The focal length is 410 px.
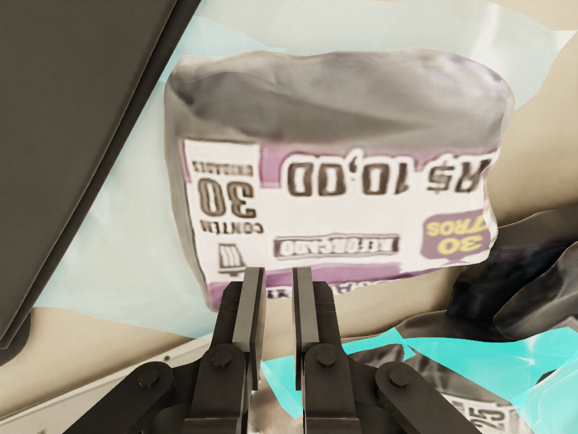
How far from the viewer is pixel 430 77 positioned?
13.8cm

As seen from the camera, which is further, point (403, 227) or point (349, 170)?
point (403, 227)

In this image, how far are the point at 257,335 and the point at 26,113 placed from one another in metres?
0.131

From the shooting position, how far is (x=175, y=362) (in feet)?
0.847

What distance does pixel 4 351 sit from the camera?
25.9 centimetres

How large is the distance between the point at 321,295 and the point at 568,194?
172 millimetres

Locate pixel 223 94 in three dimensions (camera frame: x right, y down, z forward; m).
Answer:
(-0.025, -0.047, 0.157)

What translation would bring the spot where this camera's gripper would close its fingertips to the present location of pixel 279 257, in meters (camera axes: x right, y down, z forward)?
(-0.001, -0.011, 0.044)

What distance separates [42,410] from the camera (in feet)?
0.929

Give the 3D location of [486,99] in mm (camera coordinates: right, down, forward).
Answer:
(66, -39, 138)

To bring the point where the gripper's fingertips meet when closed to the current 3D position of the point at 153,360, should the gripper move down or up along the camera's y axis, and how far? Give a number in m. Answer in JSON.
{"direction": "down", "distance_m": 0.063}

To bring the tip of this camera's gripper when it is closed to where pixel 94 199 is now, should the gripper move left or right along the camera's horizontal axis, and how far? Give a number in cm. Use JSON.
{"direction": "left", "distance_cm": 9.2}

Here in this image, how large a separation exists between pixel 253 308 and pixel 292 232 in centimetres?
5.7

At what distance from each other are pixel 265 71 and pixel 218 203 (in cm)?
5.8

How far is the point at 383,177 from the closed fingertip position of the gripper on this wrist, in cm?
6.0

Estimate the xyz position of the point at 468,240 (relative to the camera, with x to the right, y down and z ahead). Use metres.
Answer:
(0.081, 0.011, 0.187)

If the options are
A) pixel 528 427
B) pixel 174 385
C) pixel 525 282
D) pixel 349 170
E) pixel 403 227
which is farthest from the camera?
pixel 528 427

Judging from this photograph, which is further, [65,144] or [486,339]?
[486,339]

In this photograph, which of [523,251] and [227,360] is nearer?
[227,360]

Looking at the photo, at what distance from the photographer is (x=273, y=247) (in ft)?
0.619

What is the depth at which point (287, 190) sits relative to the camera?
0.165m

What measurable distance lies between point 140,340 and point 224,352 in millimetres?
188

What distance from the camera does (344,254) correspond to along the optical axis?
7.53 inches

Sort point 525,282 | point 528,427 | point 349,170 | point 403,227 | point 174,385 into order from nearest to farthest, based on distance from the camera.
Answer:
point 174,385 < point 349,170 < point 403,227 < point 525,282 < point 528,427

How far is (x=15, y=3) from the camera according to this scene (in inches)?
5.78

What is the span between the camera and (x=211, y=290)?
212 mm

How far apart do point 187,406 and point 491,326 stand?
0.197m
